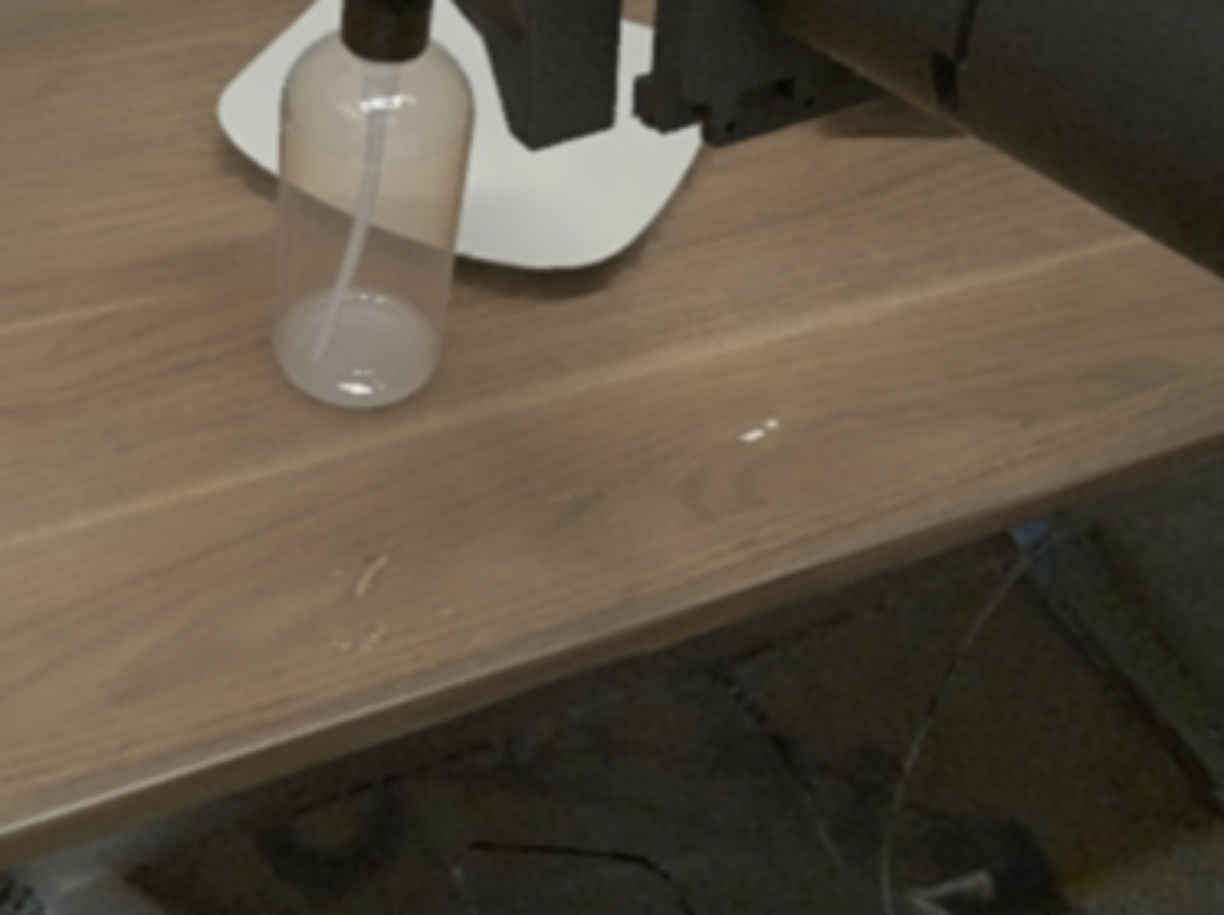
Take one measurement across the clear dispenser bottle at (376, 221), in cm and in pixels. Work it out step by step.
Real span ≈ 6.8 cm
Opposite edges: (275, 211), (458, 230)
Apparent span = sqrt((458 - 275)^2 + (230 - 211)^2) = 184 px
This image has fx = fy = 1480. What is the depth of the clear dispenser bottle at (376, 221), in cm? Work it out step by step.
Depth = focal length * real span / apparent span = 1480 * 6.8 / 184 = 54.7 cm
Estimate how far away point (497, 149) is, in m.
0.71
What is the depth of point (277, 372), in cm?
61.0
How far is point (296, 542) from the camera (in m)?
0.55
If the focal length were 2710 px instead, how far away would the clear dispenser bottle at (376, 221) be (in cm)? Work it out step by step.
Depth = focal length * real span / apparent span = 2710 * 6.8 / 184 = 100.2 cm
